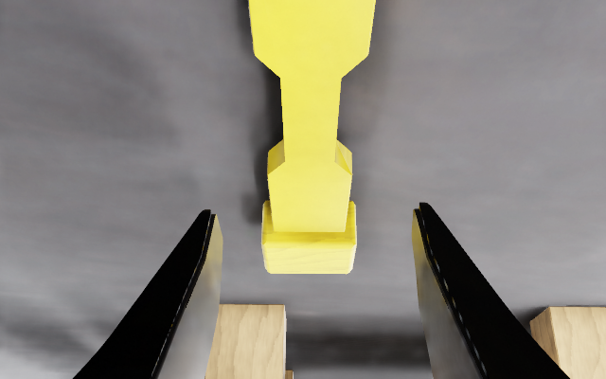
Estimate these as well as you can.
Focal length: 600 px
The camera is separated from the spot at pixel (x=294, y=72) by 9.7 centimeters.
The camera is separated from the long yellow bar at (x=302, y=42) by 9.1 centimeters.
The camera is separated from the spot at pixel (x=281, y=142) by 12.5 centimeters.
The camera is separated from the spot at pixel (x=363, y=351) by 32.6 centimeters.
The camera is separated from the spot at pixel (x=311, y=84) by 10.0 centimeters.
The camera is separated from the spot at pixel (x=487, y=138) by 13.0 centimeters.
